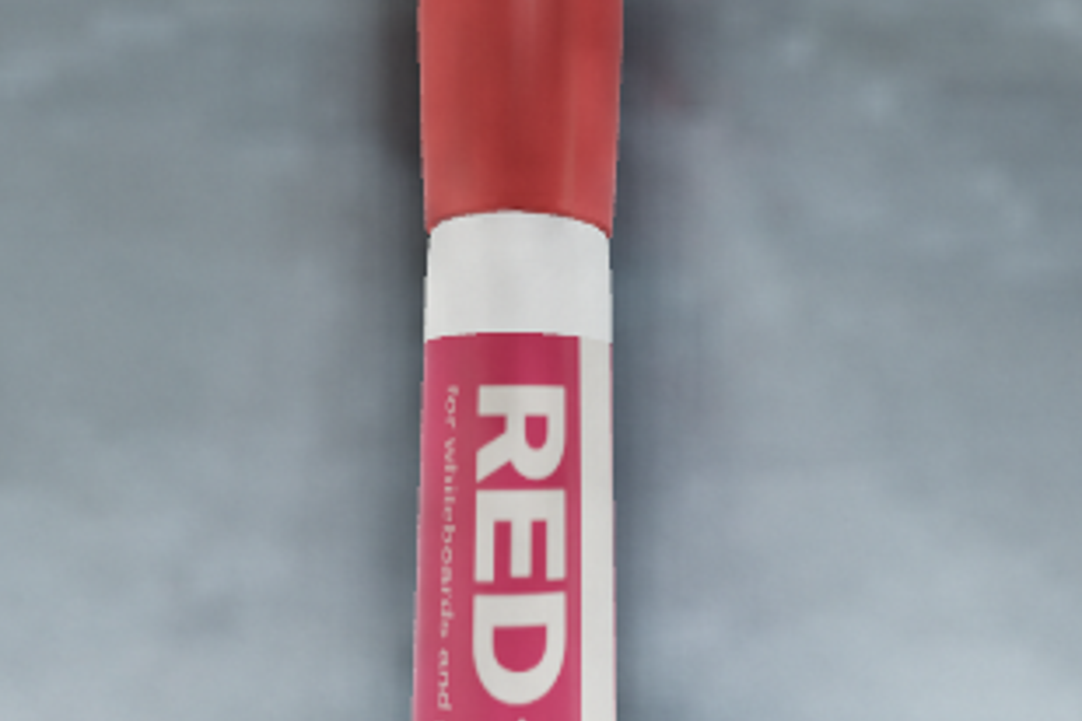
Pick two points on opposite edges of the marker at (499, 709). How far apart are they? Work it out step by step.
True size ~ 1.6 cm
Edge pixels: (413, 709), (615, 711)
Size in pixels = sqrt((615 - 413)**2 + (711 - 709)**2) = 202 px
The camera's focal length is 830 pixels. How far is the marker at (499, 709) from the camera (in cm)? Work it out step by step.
Depth = focal length * true size / size in pixels = 830 * 1.6 / 202 = 6.6 cm
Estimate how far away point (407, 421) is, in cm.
8.6
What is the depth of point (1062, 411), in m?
0.085
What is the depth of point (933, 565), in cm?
8.8
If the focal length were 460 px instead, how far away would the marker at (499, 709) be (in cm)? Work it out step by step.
Depth = focal length * true size / size in pixels = 460 * 1.6 / 202 = 3.6 cm
